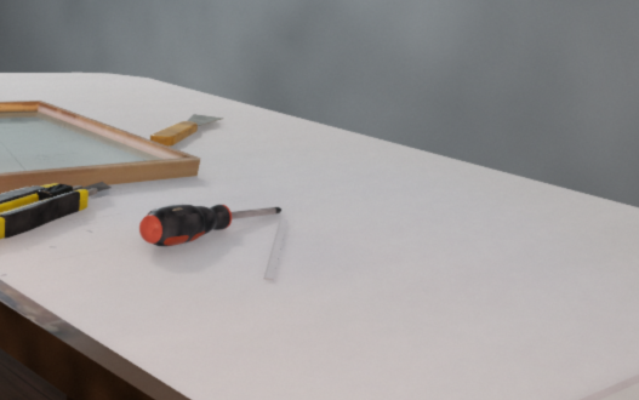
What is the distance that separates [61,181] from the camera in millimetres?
737

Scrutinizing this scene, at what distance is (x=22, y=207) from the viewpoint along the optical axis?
623mm

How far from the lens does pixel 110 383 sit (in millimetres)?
437

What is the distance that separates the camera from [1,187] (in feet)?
2.303

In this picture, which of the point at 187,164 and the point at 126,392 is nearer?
the point at 126,392

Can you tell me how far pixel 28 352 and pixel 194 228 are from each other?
0.546 feet

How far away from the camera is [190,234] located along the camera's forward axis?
62.5cm

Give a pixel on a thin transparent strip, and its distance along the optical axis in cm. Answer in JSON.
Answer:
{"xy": [269, 268], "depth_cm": 59.5}

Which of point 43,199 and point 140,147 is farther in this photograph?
point 140,147

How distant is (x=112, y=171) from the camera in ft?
2.521

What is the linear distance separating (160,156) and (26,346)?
0.395m

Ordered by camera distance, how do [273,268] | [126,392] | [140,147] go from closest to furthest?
1. [126,392]
2. [273,268]
3. [140,147]

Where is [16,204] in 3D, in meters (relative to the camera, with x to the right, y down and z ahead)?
(-0.220, 0.003, 0.642)

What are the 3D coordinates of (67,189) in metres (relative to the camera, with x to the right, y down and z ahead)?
(-0.194, -0.008, 0.679)

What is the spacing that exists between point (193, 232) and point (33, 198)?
5.13 inches

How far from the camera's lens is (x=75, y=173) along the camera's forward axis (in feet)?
2.442

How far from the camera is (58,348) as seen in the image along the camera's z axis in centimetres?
46.8

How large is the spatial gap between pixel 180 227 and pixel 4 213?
0.391 feet
